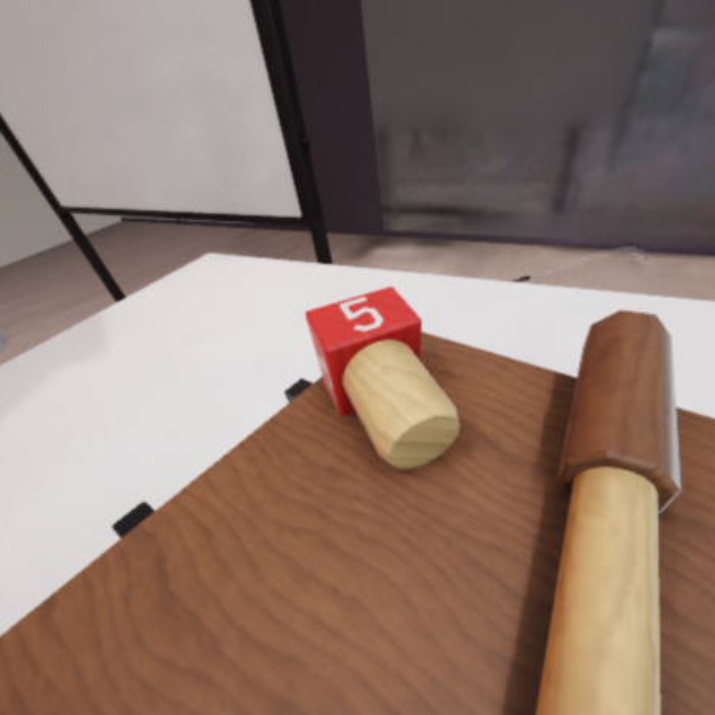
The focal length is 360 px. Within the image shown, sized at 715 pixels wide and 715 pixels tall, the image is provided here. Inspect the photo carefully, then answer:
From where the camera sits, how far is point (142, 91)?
2.881ft

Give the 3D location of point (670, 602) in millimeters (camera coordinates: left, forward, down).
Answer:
(-64, 58, 50)

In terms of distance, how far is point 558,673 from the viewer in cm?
4.4

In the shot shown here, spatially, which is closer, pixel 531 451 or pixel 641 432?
pixel 641 432

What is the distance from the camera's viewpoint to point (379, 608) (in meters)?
0.068

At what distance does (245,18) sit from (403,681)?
88.0 cm

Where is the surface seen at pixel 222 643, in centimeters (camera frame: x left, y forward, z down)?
(2.8, 6.9, 6.1)

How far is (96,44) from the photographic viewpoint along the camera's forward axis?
2.858ft

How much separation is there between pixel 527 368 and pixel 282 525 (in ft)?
0.318

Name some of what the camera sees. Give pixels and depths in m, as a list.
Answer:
- red numbered block [403,404]: 0.085 m

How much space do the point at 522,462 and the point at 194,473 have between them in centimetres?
19.0

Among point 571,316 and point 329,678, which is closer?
point 329,678

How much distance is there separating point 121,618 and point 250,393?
19.3 centimetres

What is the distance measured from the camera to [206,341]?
338mm

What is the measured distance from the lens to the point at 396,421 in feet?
0.275

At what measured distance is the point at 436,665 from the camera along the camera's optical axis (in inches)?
2.28

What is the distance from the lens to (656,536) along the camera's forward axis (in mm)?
56

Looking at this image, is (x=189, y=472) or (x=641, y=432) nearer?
(x=641, y=432)
